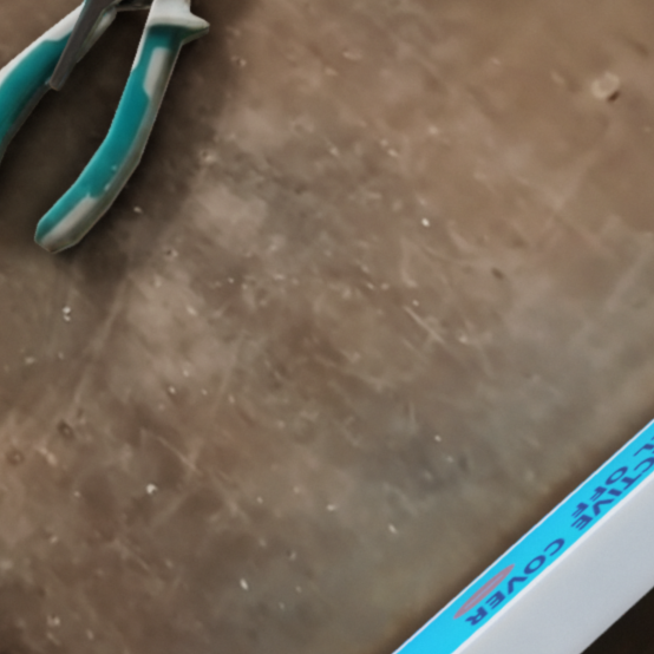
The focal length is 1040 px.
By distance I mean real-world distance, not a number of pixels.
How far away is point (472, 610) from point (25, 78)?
24.1cm

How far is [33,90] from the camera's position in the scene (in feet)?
1.201

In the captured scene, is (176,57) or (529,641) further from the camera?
(176,57)

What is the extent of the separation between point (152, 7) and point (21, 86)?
5.5cm

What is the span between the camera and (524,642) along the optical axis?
1.093ft

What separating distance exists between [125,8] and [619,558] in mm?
257

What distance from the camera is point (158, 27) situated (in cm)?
36.9

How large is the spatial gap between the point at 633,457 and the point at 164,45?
22.2 centimetres

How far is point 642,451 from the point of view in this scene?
36.7 cm

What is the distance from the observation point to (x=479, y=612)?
1.146ft

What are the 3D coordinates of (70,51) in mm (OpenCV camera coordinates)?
(-90, -97, 362)

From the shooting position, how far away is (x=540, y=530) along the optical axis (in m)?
0.375

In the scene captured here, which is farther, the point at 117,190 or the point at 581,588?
the point at 117,190

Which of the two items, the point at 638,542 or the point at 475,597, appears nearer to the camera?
the point at 638,542

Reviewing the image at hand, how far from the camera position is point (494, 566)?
380mm

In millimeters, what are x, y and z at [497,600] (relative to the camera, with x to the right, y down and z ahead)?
(56, 90, 346)

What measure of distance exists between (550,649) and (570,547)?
0.033 m

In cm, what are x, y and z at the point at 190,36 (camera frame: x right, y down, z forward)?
(-5.0, -10.6, 37.7)

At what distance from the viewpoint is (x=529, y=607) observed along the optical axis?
33.4 cm

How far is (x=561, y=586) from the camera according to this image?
335 mm

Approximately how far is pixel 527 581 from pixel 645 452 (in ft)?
0.210
